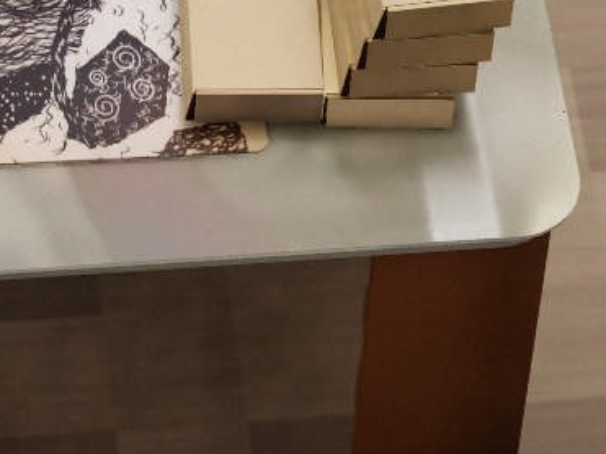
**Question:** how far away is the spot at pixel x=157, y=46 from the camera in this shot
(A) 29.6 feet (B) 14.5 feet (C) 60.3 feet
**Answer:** B

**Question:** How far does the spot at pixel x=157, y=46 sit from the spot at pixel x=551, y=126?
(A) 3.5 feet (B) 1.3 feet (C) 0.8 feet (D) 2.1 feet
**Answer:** B

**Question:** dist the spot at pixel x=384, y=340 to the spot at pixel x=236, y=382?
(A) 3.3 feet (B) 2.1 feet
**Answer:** B

